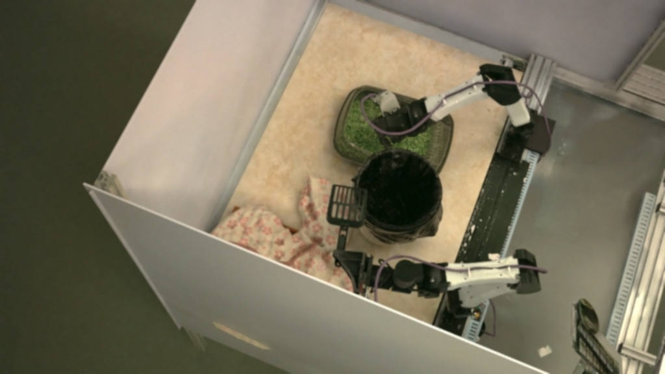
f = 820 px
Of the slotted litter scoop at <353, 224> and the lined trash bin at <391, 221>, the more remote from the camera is the lined trash bin.
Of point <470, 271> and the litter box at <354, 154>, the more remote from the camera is the litter box at <354, 154>.
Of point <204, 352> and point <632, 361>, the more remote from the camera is point <204, 352>.
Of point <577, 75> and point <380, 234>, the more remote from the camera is point <577, 75>.
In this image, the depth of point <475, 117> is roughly 267 cm.
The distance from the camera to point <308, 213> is 248 cm.
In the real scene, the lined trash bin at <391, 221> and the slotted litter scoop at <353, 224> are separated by 40 cm, point to point.
